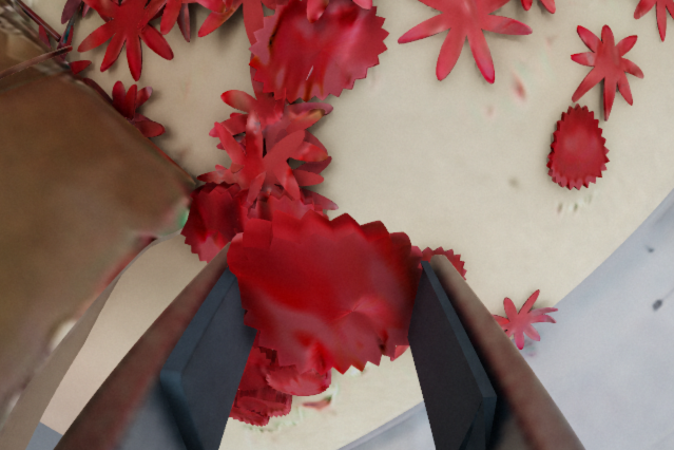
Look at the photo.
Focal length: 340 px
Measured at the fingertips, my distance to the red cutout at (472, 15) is 5 inches.
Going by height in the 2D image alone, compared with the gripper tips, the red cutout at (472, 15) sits higher.
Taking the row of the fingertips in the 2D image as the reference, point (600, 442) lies below it.
